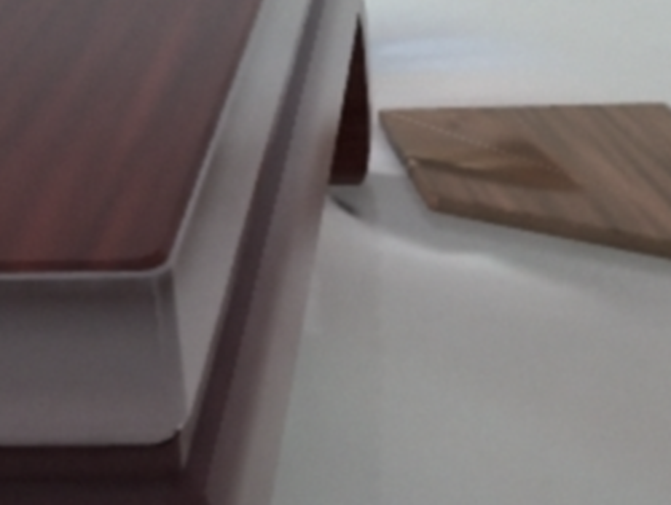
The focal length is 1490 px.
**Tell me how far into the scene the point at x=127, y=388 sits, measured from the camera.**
Estimated at 690 millimetres.

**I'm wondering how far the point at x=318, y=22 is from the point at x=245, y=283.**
It comes to 479 millimetres.

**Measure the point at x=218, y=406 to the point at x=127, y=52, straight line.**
Around 244 millimetres, point to point.

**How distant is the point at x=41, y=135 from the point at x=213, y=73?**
117 millimetres

